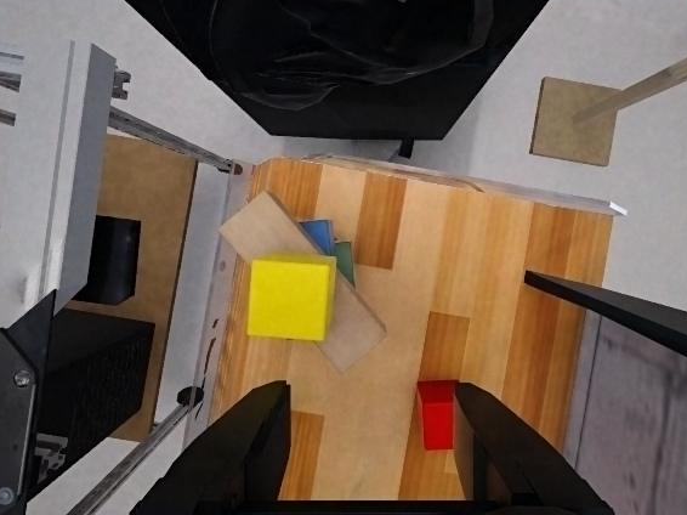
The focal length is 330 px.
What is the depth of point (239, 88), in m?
0.36
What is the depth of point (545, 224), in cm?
22.8
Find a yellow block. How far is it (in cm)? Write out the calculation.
Pixel: (301, 289)
Edges: (288, 338), (294, 254)
Apparent size = sqrt((294 - 288)**2 + (338 - 254)**2) = 84 px
Real size ~ 3.4 cm
Depth = focal length * real size / apparent size = 330 * 3.4 / 84 = 13.4 cm
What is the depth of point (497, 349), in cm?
22.8
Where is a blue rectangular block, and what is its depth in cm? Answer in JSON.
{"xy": [324, 235], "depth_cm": 16.8}
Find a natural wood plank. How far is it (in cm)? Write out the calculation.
Pixel: (271, 230)
Edges: (246, 263), (297, 220)
Apparent size = sqrt((297 - 246)**2 + (263 - 220)**2) = 67 px
Real size ~ 3.1 cm
Depth = focal length * real size / apparent size = 330 * 3.1 / 67 = 15.3 cm
